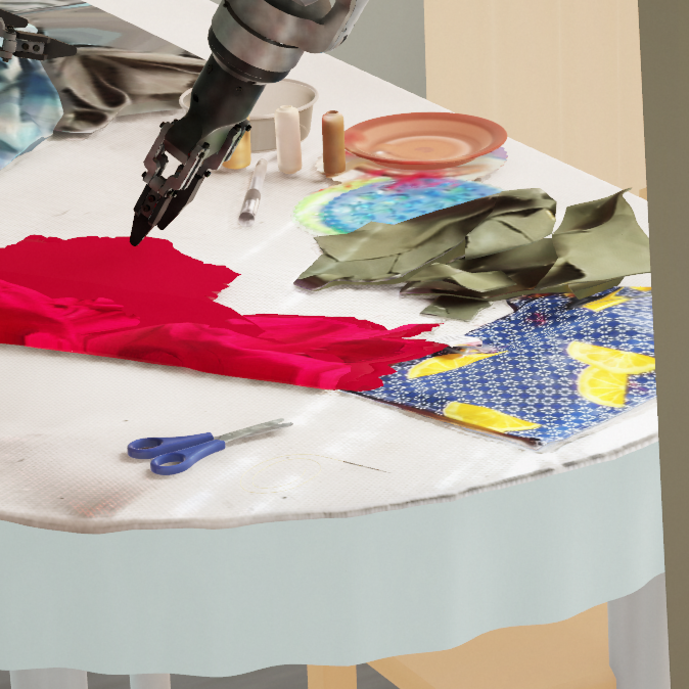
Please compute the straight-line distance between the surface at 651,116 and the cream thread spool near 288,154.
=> 1.22 m.
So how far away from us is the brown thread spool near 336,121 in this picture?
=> 3.10 m.
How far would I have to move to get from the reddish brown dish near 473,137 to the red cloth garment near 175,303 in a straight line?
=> 0.47 m.
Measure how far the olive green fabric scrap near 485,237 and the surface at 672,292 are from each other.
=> 0.92 m.
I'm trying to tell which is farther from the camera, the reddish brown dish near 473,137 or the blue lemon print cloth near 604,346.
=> The reddish brown dish.
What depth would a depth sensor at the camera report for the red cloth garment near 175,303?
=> 2.80 m.
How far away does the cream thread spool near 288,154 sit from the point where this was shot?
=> 3.12 m.
